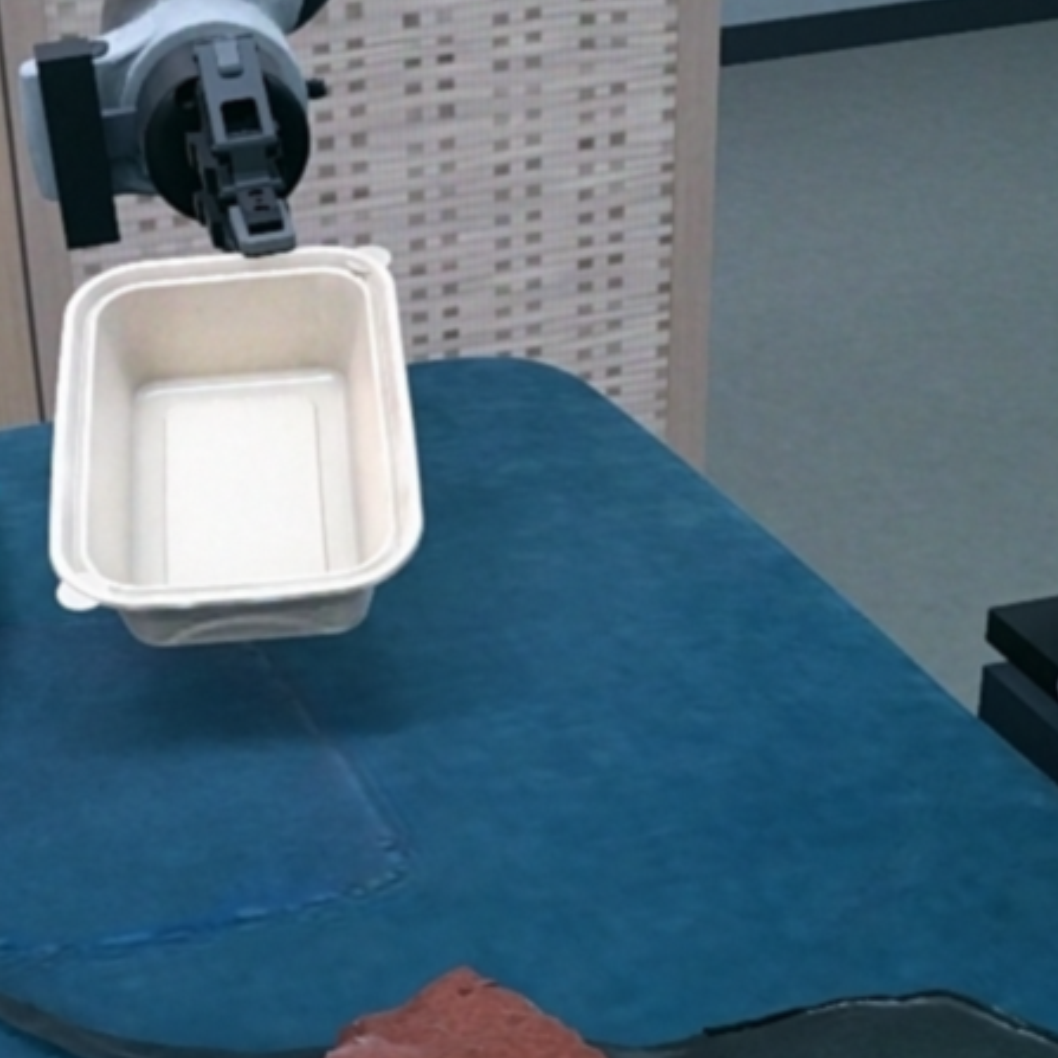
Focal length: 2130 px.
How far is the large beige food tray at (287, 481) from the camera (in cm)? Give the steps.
Physical size ≈ 12.8 cm
Opposite edges: (52, 460), (413, 433)
Size in pixels = √((413 - 52)² + (460 - 433)²) = 362 px
Depth = focal length × physical size / size in pixels = 2130 × 12.8 / 362 = 75.3 cm
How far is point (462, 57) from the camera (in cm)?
139.9
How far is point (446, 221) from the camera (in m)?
1.44
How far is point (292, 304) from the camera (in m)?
0.83
